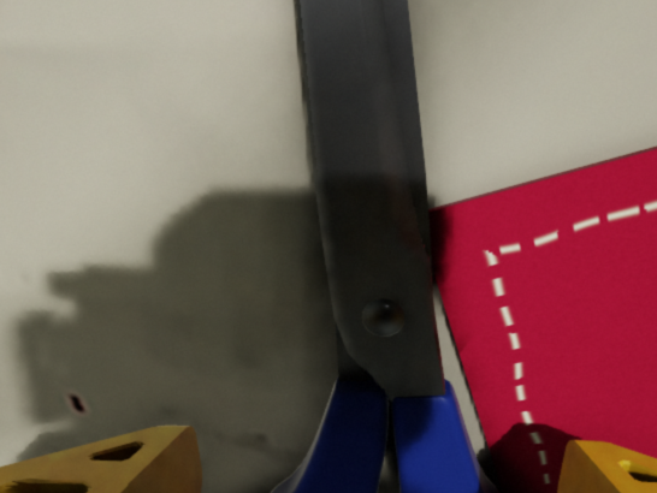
### fingers to the blue handled scissors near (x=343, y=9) how far
A: 0.141 m
B: 0.066 m
B

### Pixel (x=285, y=179): still ahead of the fingertips after they advance 0.04 m in the direction they face?
A: No
B: Yes
A

### What vertical offset, in the gripper frame, lies between pixel (x=285, y=179) and the gripper's approach axis?
A: 0.041 m up
B: 0.041 m down
A

### Is the gripper currently to the right of pixel (x=285, y=179), so that it must move left?
A: No
B: Yes
B

